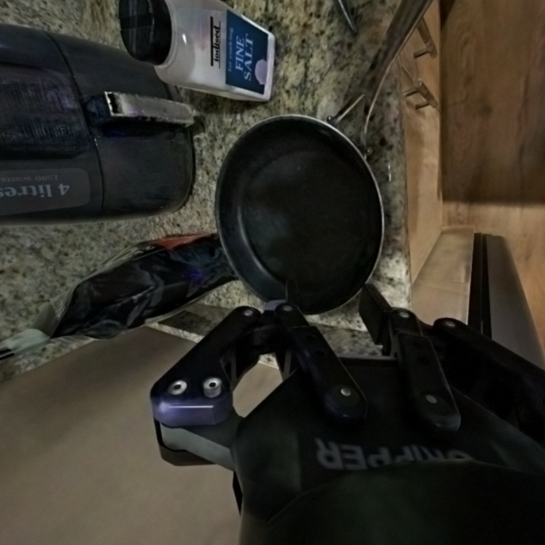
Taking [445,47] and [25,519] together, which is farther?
[445,47]

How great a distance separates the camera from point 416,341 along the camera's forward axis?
0.310 ft

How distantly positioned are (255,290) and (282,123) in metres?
0.254

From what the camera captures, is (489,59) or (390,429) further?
(489,59)

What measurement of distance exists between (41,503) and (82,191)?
35.3cm

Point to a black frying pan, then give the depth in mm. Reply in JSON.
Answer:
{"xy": [309, 172], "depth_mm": 354}

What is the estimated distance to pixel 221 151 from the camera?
0.443 meters

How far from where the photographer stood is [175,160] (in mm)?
438

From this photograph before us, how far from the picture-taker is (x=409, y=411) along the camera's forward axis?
0.071m

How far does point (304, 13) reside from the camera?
297mm

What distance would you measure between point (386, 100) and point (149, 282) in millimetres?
406

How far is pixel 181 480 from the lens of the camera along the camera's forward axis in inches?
9.55

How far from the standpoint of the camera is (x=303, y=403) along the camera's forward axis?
0.250ft

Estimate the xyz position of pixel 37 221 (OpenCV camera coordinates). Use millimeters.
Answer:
(-339, -74, 379)

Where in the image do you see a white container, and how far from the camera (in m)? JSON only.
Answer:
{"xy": [214, 52], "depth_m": 0.266}

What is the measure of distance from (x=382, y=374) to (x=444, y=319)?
0.053 m

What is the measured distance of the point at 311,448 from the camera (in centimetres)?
6.4

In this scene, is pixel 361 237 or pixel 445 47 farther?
pixel 445 47

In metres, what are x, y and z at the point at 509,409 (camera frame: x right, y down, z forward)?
(0.091, 0.052, 0.097)
